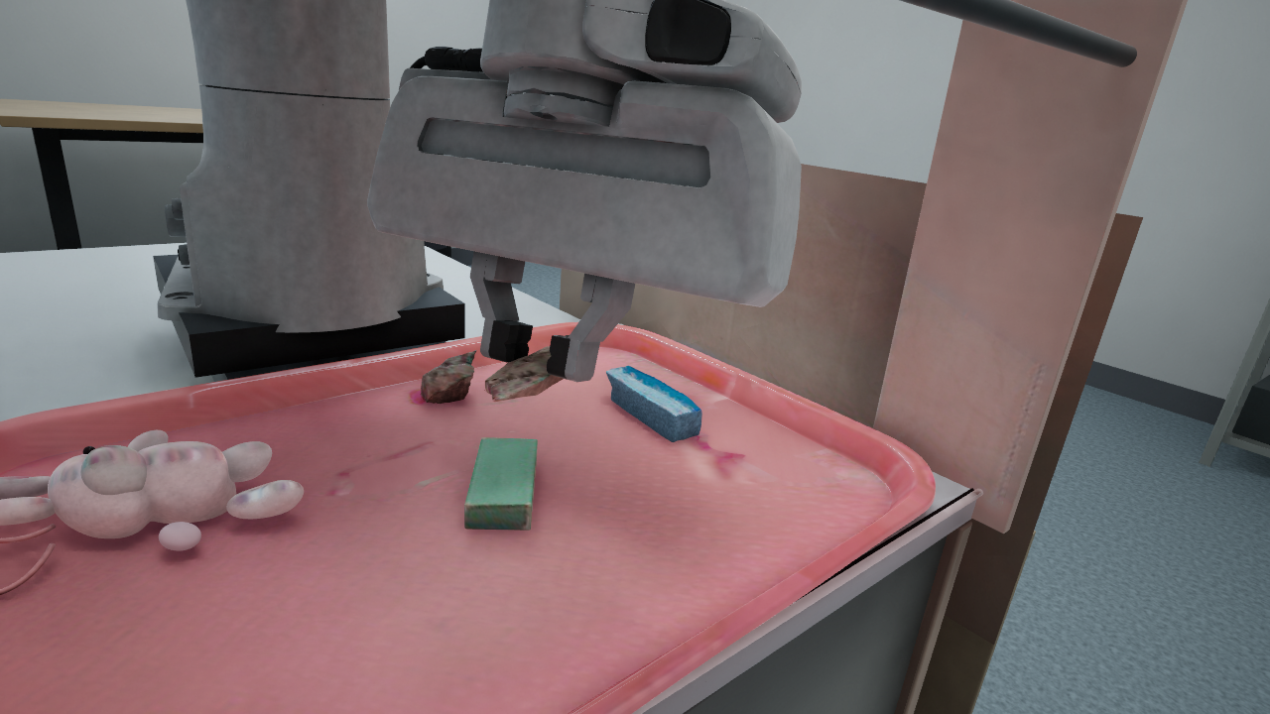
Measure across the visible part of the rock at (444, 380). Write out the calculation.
Actual span ~ 3.3 cm
Edge pixels: (420, 388), (473, 373)
Span in the image = sqrt((473 - 420)**2 + (388 - 373)**2) = 55 px
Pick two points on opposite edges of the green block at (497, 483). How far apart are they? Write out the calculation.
Actual span ~ 3.0 cm
Edge pixels: (470, 481), (534, 487)
Span in the image = sqrt((534 - 470)**2 + (487 - 481)**2) = 64 px
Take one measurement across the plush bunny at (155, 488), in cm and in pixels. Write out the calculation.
Actual span ~ 10.0 cm
Edge pixels: (37, 476), (295, 504)
Span in the image = sqrt((295 - 37)**2 + (504 - 476)**2) = 260 px
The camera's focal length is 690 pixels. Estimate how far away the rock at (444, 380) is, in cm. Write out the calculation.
Distance from the camera = focal length * actual span / span in the image = 690 * 3.3 / 55 = 41.4 cm
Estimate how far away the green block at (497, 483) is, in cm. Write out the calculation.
Distance from the camera = focal length * actual span / span in the image = 690 * 3.0 / 64 = 32.3 cm
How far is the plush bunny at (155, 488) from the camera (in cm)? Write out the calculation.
Distance from the camera = focal length * actual span / span in the image = 690 * 10.0 / 260 = 26.5 cm
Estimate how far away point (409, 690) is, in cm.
22.0
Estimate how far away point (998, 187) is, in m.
0.350
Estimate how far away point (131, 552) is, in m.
0.269
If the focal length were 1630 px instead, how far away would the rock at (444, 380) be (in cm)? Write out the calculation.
Distance from the camera = focal length * actual span / span in the image = 1630 * 3.3 / 55 = 97.8 cm
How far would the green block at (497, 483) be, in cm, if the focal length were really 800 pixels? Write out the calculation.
Distance from the camera = focal length * actual span / span in the image = 800 * 3.0 / 64 = 37.5 cm
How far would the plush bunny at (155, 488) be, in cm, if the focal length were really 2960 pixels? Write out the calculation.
Distance from the camera = focal length * actual span / span in the image = 2960 * 10.0 / 260 = 113.8 cm
